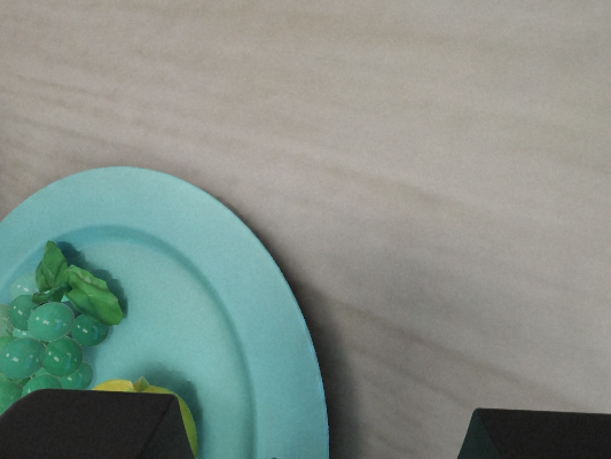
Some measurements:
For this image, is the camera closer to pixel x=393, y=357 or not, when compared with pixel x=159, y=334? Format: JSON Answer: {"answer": true}
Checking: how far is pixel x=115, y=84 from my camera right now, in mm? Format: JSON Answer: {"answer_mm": 235}
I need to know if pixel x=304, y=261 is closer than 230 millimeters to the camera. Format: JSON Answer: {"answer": true}
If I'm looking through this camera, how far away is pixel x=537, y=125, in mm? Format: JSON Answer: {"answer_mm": 156}
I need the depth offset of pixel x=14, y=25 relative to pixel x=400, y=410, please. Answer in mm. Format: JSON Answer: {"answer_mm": 115}
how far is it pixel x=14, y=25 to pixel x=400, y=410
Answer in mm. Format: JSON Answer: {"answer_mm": 337}
